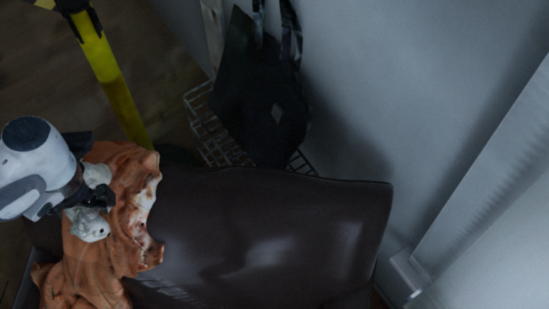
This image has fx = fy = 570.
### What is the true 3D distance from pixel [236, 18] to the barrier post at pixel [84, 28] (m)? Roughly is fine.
Close to 0.5 metres.

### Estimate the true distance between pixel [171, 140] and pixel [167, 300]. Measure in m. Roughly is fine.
Around 1.0 metres.

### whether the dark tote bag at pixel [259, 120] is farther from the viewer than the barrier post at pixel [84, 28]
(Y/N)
Y

